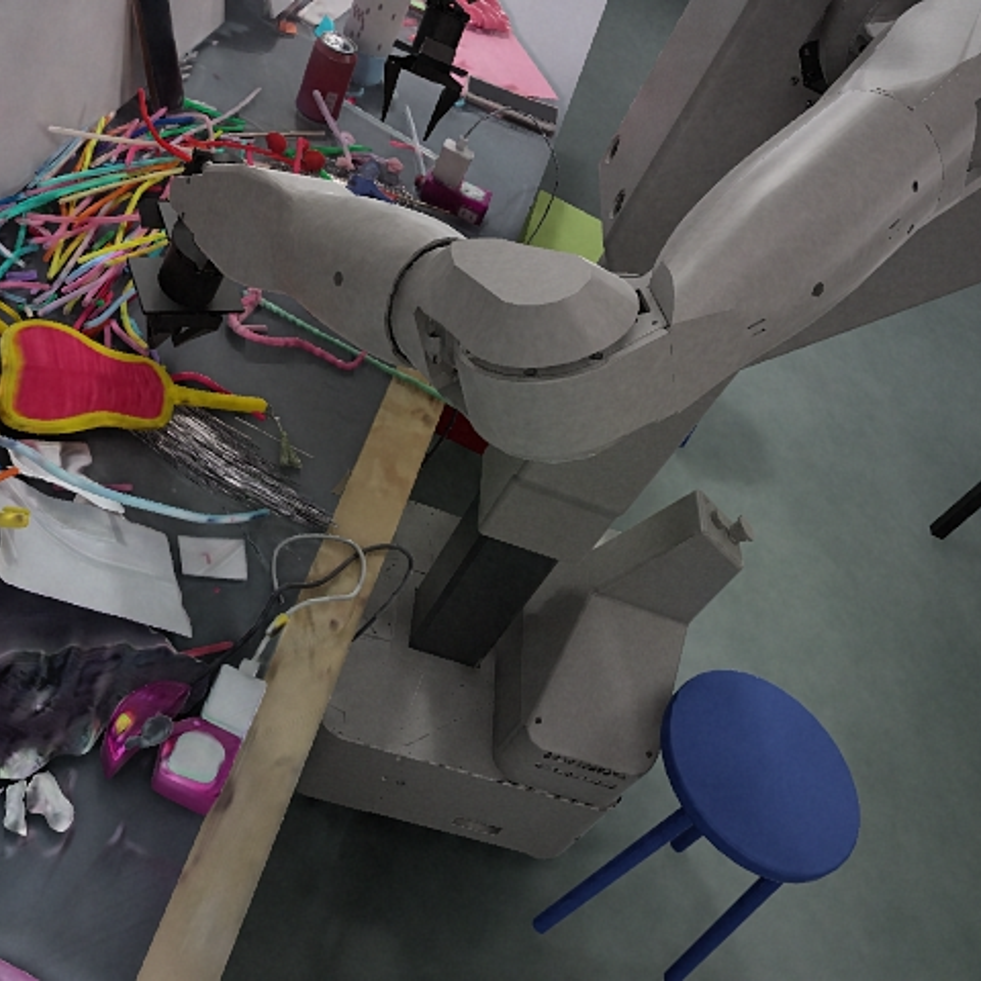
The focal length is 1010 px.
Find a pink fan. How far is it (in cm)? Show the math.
Pixel: (31, 391)
Edge pixels: (2, 371), (271, 406)
Size in pixels = √((271 − 2)² + (406 − 371)²) = 271 px
True size ≈ 26.0 cm
Distance from the camera = focal length × true size / size in pixels = 1010 × 26.0 / 271 = 96.9 cm
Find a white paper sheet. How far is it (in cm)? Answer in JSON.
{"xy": [41, 554], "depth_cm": 76.9}
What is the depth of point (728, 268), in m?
0.59
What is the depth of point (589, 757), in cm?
145.6
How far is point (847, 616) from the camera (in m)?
2.50
